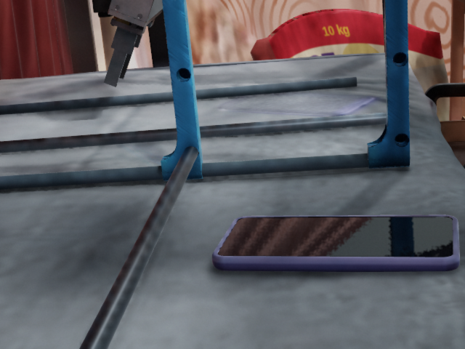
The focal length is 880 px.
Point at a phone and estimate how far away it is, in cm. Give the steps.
Location: (267, 237)
Edges: (218, 244), (459, 243)
Apparent size = √((459 − 218)² + (244 − 243)²) = 241 px
Real size ≈ 15.9 cm
Depth = focal length × real size ÷ apparent size = 880 × 15.9 ÷ 241 = 58.1 cm
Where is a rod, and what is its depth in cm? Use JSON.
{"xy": [97, 100], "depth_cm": 110.4}
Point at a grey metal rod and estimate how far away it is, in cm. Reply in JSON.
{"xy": [374, 119], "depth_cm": 89.7}
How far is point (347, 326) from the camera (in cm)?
48.7
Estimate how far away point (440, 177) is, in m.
0.73
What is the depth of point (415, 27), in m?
2.02
